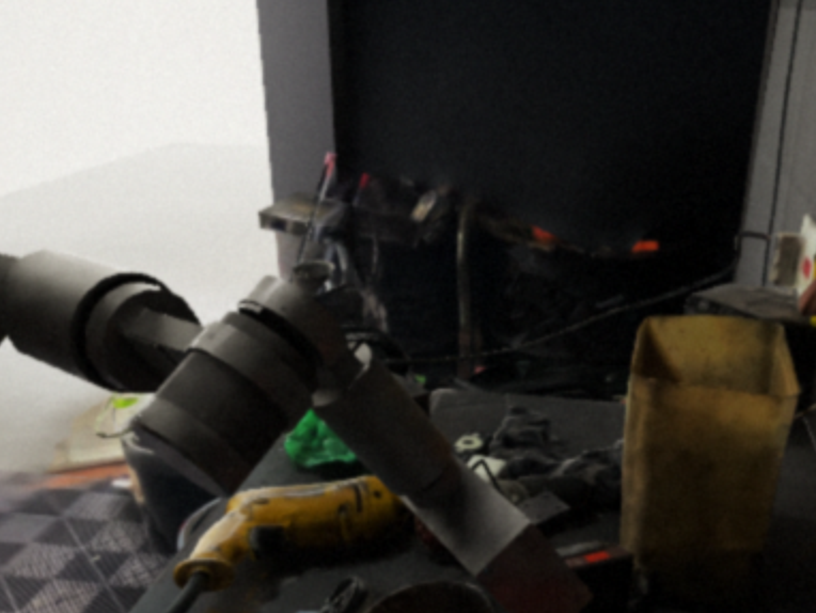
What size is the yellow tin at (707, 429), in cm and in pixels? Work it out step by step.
Physical span ~ 28.5 cm
Opposite edges: (684, 600), (724, 316)
Apparent span = sqrt((724 - 684)**2 + (600 - 316)**2) = 287 px
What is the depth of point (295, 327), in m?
0.446
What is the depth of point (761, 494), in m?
0.771
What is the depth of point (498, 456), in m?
1.060
